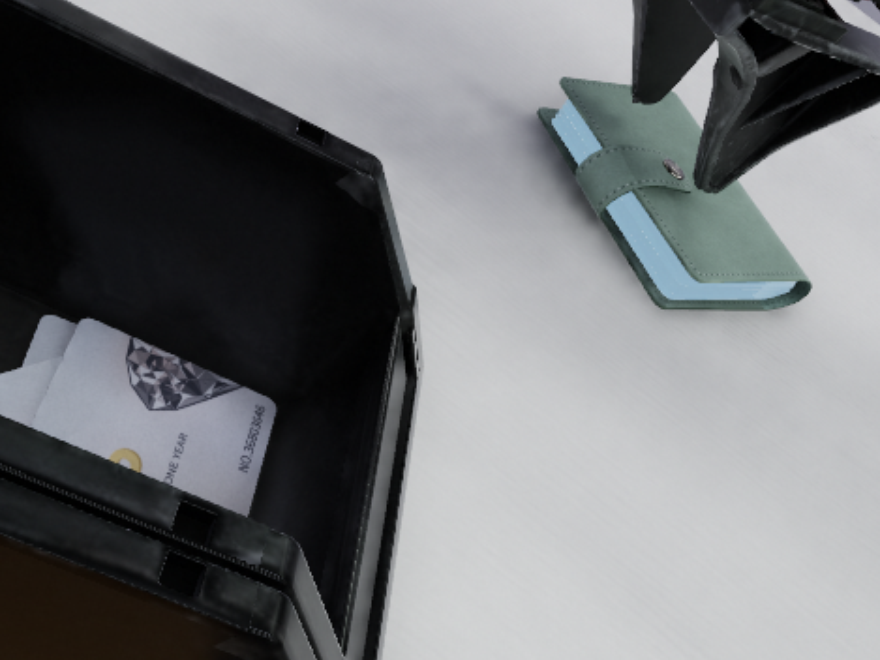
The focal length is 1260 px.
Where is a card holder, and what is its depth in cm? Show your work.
Pixel: (614, 152)
Edge pixels: (579, 78), (745, 311)
Apparent size = sqrt((745 - 579)^2 + (311 - 78)^2) = 286 px
Actual size ≈ 11.1 cm
Distance from the camera = focal length * actual size / apparent size = 1260 * 11.1 / 286 = 48.9 cm
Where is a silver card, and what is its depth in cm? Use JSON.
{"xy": [53, 329], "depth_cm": 30.9}
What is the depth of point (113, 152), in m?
0.28
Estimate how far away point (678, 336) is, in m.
0.45
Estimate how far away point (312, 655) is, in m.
0.21
